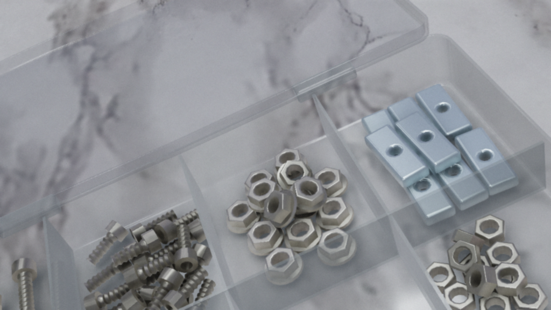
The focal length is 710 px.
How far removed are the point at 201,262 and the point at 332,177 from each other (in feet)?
0.167

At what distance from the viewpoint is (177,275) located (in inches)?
8.46

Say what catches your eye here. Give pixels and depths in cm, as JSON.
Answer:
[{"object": "short screw", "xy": [119, 233], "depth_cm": 24.1}, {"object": "loose hex nuts", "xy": [481, 273], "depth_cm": 18.4}, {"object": "slot nut", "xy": [404, 171], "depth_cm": 21.8}, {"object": "short screws", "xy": [182, 261], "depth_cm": 21.6}, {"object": "loose flange nuts", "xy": [308, 200], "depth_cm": 21.9}, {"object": "long screw", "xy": [26, 271], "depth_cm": 24.0}]

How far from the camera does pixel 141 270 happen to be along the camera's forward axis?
0.219 metres

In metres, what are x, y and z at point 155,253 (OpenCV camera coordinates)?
(-0.038, 0.031, 0.228)

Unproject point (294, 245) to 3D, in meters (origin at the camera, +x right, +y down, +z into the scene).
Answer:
(0.006, 0.028, 0.219)

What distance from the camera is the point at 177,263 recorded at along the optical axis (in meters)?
0.216

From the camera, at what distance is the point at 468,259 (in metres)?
0.196

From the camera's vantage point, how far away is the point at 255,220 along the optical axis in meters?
0.232

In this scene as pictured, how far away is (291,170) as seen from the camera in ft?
0.782

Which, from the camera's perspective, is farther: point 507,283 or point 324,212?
point 324,212

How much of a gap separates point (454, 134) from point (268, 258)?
72mm

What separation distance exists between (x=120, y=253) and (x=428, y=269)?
9.6 centimetres

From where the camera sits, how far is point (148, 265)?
21.9 cm

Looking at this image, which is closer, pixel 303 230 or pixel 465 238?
pixel 465 238

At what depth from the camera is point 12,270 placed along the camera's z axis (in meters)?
0.240

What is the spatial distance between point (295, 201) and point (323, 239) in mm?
15
